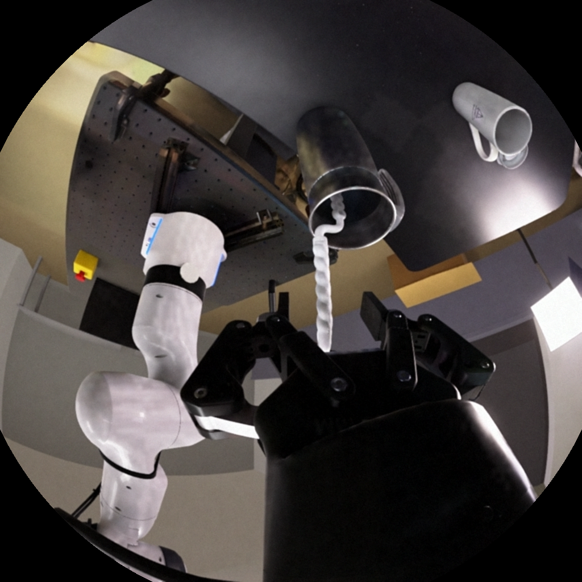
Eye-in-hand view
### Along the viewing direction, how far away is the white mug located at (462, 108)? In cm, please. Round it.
19

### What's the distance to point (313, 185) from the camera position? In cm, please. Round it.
20

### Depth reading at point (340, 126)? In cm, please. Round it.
21

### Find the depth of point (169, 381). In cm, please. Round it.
28

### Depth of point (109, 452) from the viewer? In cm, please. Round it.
15

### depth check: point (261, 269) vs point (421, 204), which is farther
point (261, 269)

